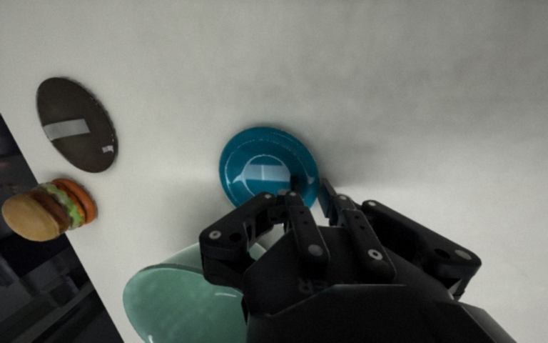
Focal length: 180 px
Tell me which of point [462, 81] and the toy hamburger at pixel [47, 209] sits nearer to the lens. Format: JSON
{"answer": "point [462, 81]"}
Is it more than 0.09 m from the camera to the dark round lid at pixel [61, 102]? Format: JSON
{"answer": true}
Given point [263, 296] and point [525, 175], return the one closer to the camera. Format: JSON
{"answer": "point [263, 296]"}
